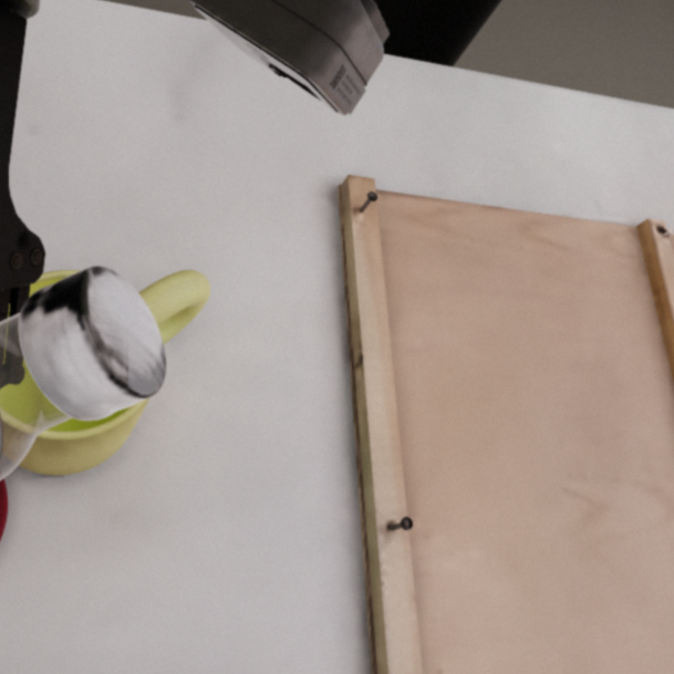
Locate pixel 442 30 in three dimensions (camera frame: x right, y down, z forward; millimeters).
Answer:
(104, -304, 710)

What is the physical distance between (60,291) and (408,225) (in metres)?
0.36

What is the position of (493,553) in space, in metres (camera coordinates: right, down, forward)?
(0.099, 0.136, 0.472)

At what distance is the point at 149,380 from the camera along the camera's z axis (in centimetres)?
22.0

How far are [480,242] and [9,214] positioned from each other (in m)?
0.37

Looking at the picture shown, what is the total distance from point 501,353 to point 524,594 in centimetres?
15.9

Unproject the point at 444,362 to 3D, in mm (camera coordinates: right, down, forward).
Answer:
(74, 17, 507)

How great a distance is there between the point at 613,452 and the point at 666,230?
0.677 ft

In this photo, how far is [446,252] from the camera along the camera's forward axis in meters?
0.54

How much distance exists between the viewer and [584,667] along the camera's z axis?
1.532ft

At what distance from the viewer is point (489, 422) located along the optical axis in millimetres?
503

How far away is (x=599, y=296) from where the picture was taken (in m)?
0.58

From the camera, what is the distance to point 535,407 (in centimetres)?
51.9

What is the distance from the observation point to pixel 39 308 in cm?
20.6

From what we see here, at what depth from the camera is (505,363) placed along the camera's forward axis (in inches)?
20.60

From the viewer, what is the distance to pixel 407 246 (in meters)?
0.53
